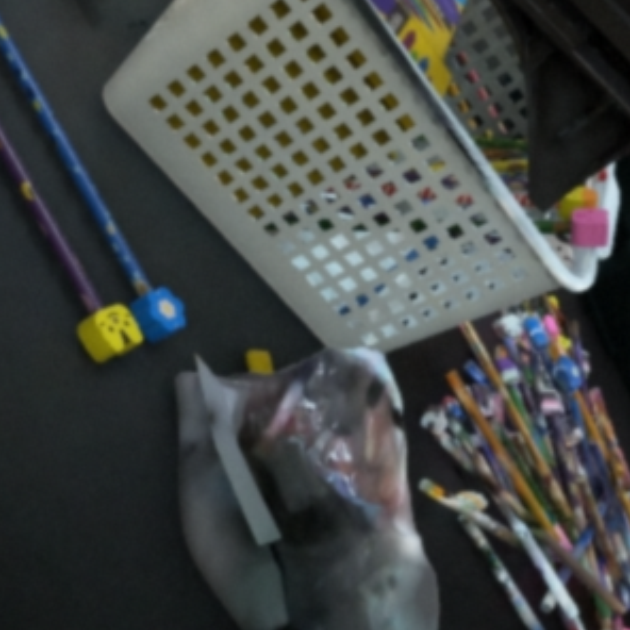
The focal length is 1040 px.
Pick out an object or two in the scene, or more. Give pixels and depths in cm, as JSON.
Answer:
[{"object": "dark purple pencil", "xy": [103, 328], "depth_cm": 48.1}]

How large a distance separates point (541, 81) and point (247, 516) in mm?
243

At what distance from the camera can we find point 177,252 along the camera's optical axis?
0.564 m

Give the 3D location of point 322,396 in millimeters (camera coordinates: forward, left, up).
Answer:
(537, -4, -42)

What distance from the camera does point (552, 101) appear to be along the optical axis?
1.618 ft

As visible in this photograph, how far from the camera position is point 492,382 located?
731 mm

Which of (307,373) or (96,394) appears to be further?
(307,373)

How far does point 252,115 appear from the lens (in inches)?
20.94

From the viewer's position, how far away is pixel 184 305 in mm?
550

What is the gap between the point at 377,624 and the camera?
0.508 m

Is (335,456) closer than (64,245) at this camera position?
No

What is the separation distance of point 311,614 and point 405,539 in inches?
2.74

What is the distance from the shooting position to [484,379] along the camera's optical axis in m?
0.735

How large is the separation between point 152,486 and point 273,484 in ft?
0.198

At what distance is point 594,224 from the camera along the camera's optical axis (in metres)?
0.538

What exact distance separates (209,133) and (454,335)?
25.8cm

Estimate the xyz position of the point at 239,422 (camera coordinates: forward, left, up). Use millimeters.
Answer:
(511, 36, -53)
